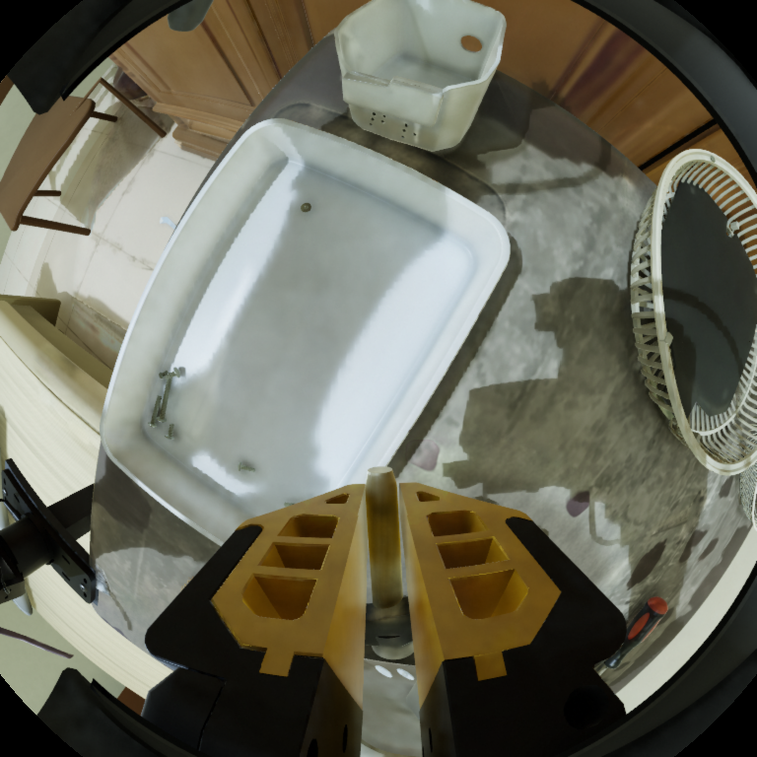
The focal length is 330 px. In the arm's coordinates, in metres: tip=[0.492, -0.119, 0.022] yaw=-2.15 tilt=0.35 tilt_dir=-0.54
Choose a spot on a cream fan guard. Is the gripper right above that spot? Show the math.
Cream fan guard: pixel (702, 453)
Where the gripper would land: (383, 417)
Offset right in the image ≈ 0.207 m
Offset up in the image ≈ -0.028 m
Image right, in the arm's axes = (cos(yaw), sin(yaw)) = (cos(-2.15), sin(-2.15)) = (-0.547, -0.837)
Image up, in the arm's axes = (-sin(yaw), cos(yaw)) = (0.837, -0.547)
Move = offset right × image right + offset up × image up = 0.207 × (-0.547, -0.837) + (-0.028) × (0.837, -0.547) = (-0.137, -0.158) m
New position = tip + move = (0.492, -0.119) + (-0.137, -0.158) = (0.355, -0.277) m
Length of the move = √((-0.137)² + (-0.158)²) = 0.209 m
Lined up (within 0.02 m)? 0.209 ≥ 0.02, so no
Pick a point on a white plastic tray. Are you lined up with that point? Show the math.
White plastic tray: pixel (341, 325)
Where the gripper would land: (383, 417)
Offset right in the image ≈ -0.022 m
Offset up in the image ≈ 0.056 m
Image right, in the arm's axes = (cos(yaw), sin(yaw)) = (cos(-2.15), sin(-2.15)) = (-0.547, -0.837)
Image up, in the arm's axes = (-sin(yaw), cos(yaw)) = (0.837, -0.547)
Move = offset right × image right + offset up × image up = -0.022 × (-0.547, -0.837) + 0.056 × (0.837, -0.547) = (0.059, -0.012) m
New position = tip + move = (0.492, -0.119) + (0.059, -0.012) = (0.551, -0.131) m
Length of the move = √(0.059² + (-0.012)²) = 0.060 m
Lined up (within 0.02 m)? 0.060 ≥ 0.02, so no
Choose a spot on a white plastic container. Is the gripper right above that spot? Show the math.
White plastic container: pixel (396, 86)
Where the gripper would land: (383, 417)
Offset right in the image ≈ 0.015 m
Offset up in the image ≈ 0.174 m
Image right, in the arm's axes = (cos(yaw), sin(yaw)) = (cos(-2.15), sin(-2.15)) = (-0.547, -0.837)
Image up, in the arm's axes = (-sin(yaw), cos(yaw)) = (0.837, -0.547)
Move = offset right × image right + offset up × image up = 0.015 × (-0.547, -0.837) + 0.174 × (0.837, -0.547) = (0.137, -0.108) m
New position = tip + move = (0.492, -0.119) + (0.137, -0.108) = (0.629, -0.227) m
Length of the move = √(0.137² + (-0.108)²) = 0.174 m
Lined up (within 0.02 m)? 0.174 ≥ 0.02, so no
